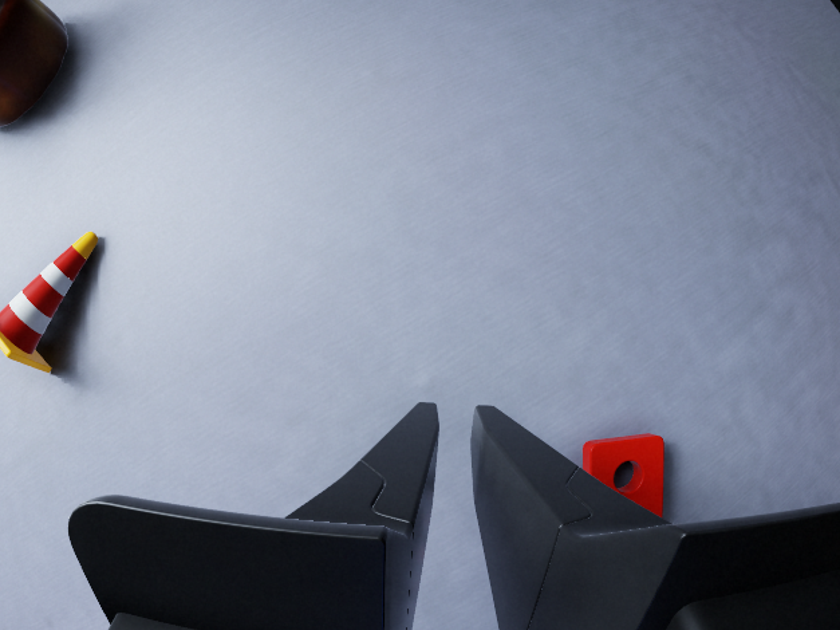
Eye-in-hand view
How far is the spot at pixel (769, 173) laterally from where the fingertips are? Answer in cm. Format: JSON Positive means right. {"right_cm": 12.6}
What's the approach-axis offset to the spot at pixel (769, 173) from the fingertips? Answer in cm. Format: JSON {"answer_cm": 6.8}
